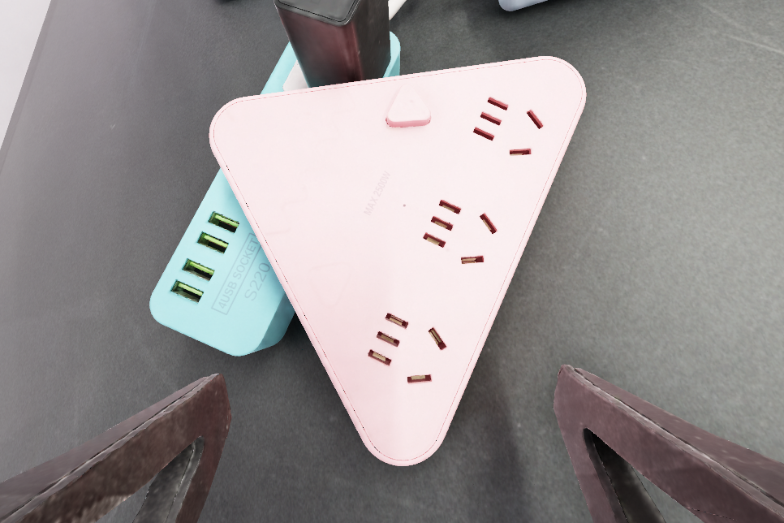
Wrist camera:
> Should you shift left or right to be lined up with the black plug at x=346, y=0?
left
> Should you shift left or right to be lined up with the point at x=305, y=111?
left
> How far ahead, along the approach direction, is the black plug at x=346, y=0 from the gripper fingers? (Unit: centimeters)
5.5 centimeters
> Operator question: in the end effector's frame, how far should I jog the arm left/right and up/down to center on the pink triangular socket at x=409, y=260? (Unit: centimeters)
right by 0.6 centimeters, up by 2.5 centimeters
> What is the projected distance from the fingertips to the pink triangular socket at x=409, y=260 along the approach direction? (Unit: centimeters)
3.2 centimeters
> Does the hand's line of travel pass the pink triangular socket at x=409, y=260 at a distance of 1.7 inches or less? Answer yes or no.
yes
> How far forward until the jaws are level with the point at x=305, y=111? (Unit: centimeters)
5.8 centimeters
